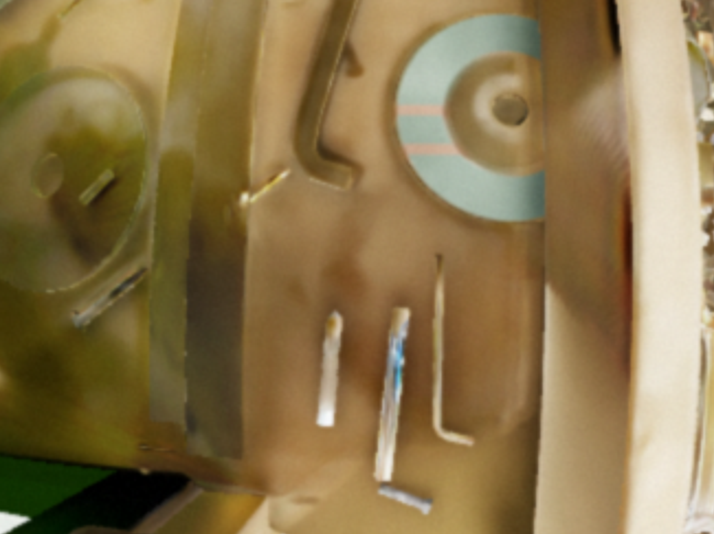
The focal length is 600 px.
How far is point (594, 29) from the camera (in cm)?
15.1
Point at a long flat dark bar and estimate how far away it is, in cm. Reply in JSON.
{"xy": [231, 29], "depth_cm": 25.1}
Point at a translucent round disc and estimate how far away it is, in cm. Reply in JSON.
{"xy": [45, 227], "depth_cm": 25.7}
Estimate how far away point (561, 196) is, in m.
0.209
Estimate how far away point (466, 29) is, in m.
0.245
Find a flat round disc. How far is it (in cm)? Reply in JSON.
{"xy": [504, 176], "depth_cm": 24.8}
